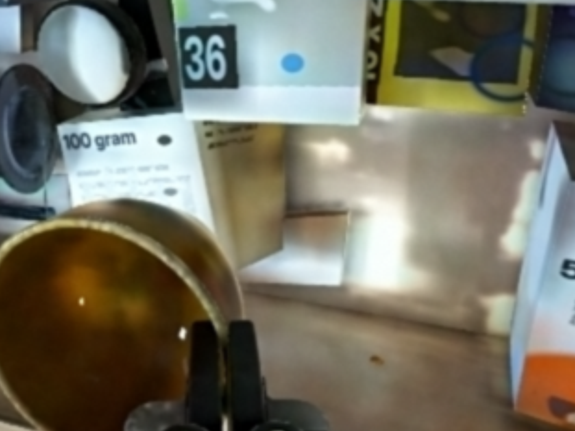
The separation between the fingertips and the short cylinder measures 24 centimeters.
